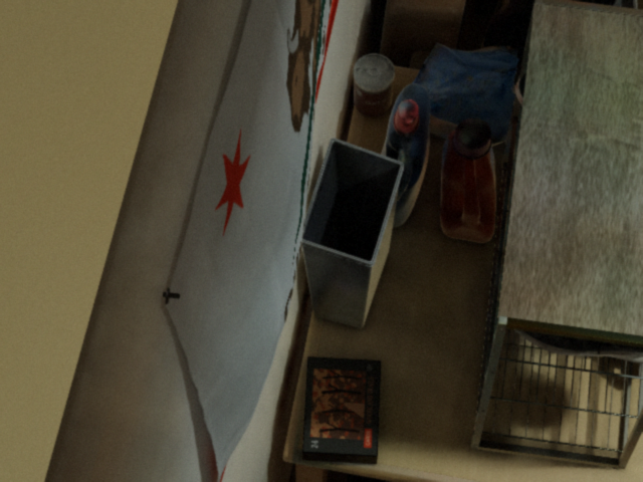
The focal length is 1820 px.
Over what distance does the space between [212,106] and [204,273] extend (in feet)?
0.700

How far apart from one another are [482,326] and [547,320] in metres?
0.680

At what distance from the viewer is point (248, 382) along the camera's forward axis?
250.3 cm

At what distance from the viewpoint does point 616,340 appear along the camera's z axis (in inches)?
114.90

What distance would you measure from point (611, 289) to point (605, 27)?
1.629 feet

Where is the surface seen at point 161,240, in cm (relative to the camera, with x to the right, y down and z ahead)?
(-16.7, -0.1, 189.3)

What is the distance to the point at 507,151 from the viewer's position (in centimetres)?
368.5

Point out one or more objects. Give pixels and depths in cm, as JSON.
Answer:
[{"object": "can", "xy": [368, 105], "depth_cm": 376.6}, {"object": "red detergent bottle", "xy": [468, 194], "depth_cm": 351.7}, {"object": "black box", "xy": [342, 413], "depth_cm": 348.1}, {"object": "metal shoe rack", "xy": [556, 225], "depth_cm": 300.3}, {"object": "gray container", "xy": [347, 174], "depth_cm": 346.5}]

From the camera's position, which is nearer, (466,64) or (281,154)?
(281,154)

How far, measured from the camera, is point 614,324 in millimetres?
2930

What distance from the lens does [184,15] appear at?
5.859 feet

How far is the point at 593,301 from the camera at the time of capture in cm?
294.6

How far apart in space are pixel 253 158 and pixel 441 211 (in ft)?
4.657

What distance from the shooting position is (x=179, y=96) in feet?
6.043

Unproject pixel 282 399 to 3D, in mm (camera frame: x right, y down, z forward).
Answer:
(-77, 315, 3619)

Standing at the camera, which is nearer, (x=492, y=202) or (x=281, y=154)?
(x=281, y=154)

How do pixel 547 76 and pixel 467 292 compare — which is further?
pixel 467 292

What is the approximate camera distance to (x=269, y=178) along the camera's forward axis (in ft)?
7.812
